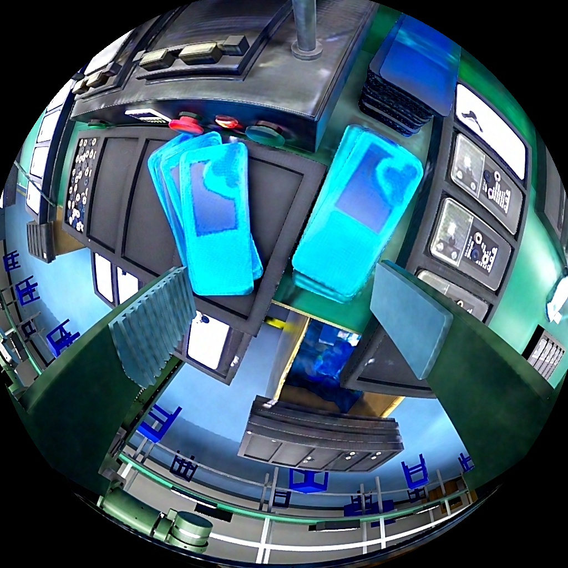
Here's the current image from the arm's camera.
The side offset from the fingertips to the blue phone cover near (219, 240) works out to 63 mm left.
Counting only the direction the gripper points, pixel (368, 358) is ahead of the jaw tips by 106 mm.
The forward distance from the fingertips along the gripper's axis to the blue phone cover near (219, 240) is 123 mm.
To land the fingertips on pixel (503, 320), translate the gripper 420 mm right, 115 mm down and 96 mm forward.
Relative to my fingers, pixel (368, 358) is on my right.
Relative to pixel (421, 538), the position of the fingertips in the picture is higher.
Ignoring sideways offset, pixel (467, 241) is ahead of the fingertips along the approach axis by 103 mm.
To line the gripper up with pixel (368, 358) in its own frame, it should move 113 mm right and 147 mm down.
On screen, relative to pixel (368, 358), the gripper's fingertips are higher.
